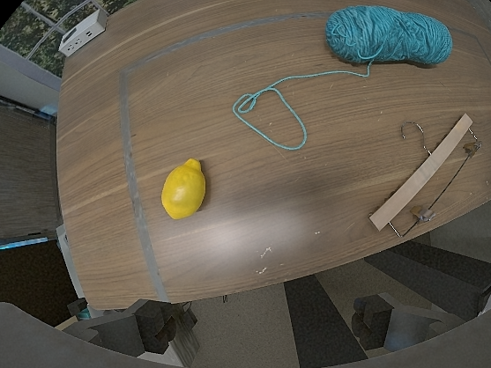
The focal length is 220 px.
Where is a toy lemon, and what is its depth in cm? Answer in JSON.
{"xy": [184, 198], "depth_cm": 26.6}
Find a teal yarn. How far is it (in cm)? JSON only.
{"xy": [385, 33], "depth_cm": 20.4}
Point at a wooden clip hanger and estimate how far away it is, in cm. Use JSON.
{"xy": [405, 196], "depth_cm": 28.9}
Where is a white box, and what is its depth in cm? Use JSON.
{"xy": [88, 33], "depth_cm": 29.0}
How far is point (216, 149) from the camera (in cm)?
31.7
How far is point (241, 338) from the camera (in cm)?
122.4
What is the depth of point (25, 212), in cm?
93.5
